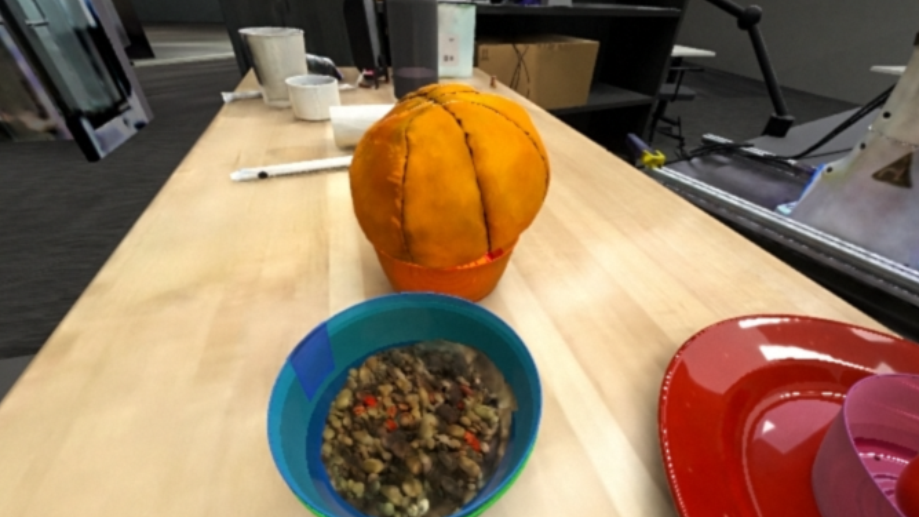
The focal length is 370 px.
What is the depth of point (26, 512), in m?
0.168
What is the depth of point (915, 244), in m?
0.436
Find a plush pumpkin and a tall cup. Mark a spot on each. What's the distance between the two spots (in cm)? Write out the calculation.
Plush pumpkin: at (407, 204), depth ≈ 20.8 cm
Tall cup: at (284, 48), depth ≈ 61.2 cm
Gap across the image ≈ 42.6 cm
Depth gap = 61.2 - 20.8 = 40.4 cm
Total distance = √(gap across the image² + depth gap²) = √(42.6² + 40.4²) = 58.7 cm
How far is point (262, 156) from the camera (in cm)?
49.6
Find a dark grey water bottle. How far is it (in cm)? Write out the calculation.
Location: (411, 58)
Edges: (390, 41), (438, 37)
Apparent size = √((438 - 390)² + (41 - 37)²) = 48 px
Physical size ≈ 8.9 cm
Depth = focal length · physical size / apparent size = 370 · 8.9 / 48 = 68.6 cm
